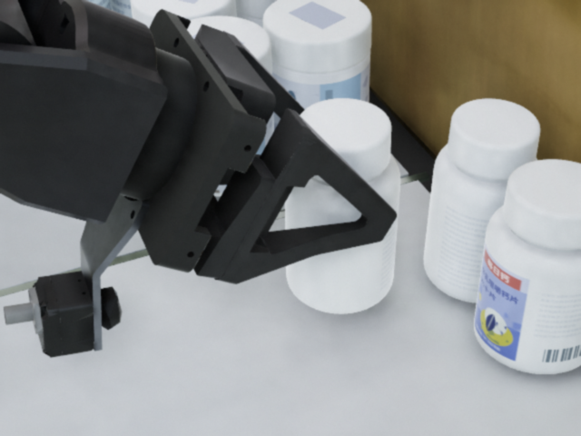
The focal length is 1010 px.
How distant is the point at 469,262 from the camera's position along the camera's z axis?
464mm

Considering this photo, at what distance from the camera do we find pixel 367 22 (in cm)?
53.1

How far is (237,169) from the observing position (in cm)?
34.7

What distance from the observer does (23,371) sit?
45.4 centimetres

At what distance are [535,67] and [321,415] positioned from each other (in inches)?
7.17

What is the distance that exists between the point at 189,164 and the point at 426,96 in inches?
9.61

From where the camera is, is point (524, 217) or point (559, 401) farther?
point (559, 401)

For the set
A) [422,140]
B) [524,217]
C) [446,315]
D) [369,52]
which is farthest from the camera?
[422,140]

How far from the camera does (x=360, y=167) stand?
0.40 m

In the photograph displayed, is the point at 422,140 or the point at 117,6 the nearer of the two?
the point at 422,140

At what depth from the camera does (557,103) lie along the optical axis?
446 millimetres

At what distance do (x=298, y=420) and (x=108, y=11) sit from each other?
0.19 meters

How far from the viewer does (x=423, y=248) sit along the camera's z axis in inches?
20.29

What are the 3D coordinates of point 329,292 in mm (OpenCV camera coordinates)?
(17, 33, 441)

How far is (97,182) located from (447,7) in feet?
0.80

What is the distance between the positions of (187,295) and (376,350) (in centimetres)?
9.7

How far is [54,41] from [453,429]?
0.740ft

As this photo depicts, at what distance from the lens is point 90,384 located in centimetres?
44.8

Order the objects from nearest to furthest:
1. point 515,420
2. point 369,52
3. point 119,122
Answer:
1. point 119,122
2. point 515,420
3. point 369,52

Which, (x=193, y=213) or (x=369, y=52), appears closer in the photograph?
(x=193, y=213)

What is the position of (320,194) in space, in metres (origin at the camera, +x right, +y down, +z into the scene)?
(0.012, -0.009, 0.411)

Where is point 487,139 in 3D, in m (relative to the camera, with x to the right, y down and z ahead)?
(0.085, -0.034, 0.434)

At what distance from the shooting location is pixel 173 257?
1.171 feet
